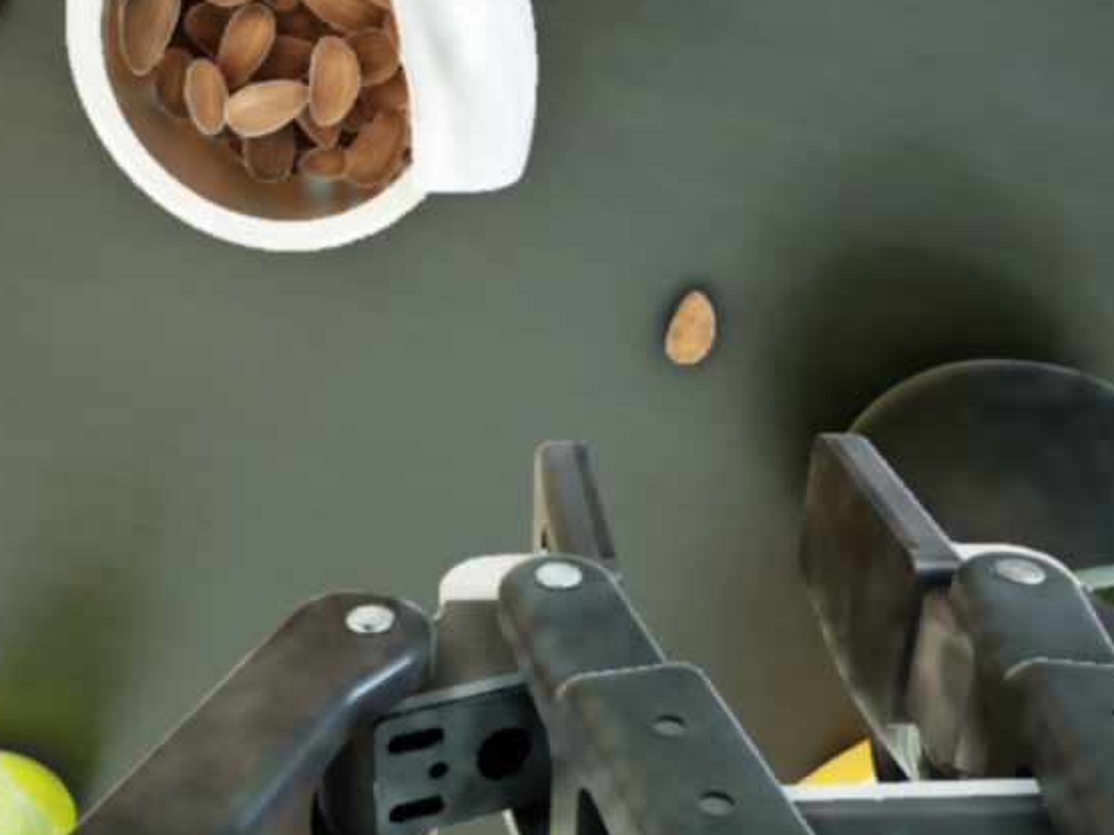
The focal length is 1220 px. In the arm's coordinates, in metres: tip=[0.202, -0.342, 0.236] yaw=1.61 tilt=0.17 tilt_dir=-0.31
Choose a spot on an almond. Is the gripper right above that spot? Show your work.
Almond: at (681, 348)
Spot straight below the gripper: (611, 103)
Gap right in the image ≈ 0.024 m
Gap up in the image ≈ -0.067 m
Image right, in the arm's axes = (cos(yaw), sin(yaw)) = (cos(1.61), sin(1.61)) = (-0.039, 0.999)
Image up, in the arm's axes = (-sin(yaw), cos(yaw)) = (-0.999, -0.039)
Move = gap right × image right + gap up × image up = 0.024 × (-0.039, 0.999) + (-0.067) × (-0.999, -0.039) = (0.066, 0.027) m
Target = tip + move = (0.202, -0.342) + (0.066, 0.027) = (0.268, -0.315) m
Distance to move = √(0.066² + 0.027²) = 0.071 m
Lined up (within 0.02 m)? 0.071 ≥ 0.02, so no
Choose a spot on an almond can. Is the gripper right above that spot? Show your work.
Almond can: at (298, 41)
Spot straight below the gripper: (611, 103)
Gap right in the image ≈ -0.075 m
Gap up in the image ≈ 0.022 m
Image right, in the arm's axes = (cos(yaw), sin(yaw)) = (cos(1.61), sin(1.61)) = (-0.039, 0.999)
Image up, in the arm's axes = (-sin(yaw), cos(yaw)) = (-0.999, -0.039)
Move = gap right × image right + gap up × image up = -0.075 × (-0.039, 0.999) + 0.022 × (-0.999, -0.039) = (-0.019, -0.076) m
Target = tip + move = (0.202, -0.342) + (-0.019, -0.076) = (0.183, -0.418) m
Distance to move = √((-0.019)² + (-0.076)²) = 0.078 m
Lined up (within 0.02 m)? 0.078 ≥ 0.02, so no
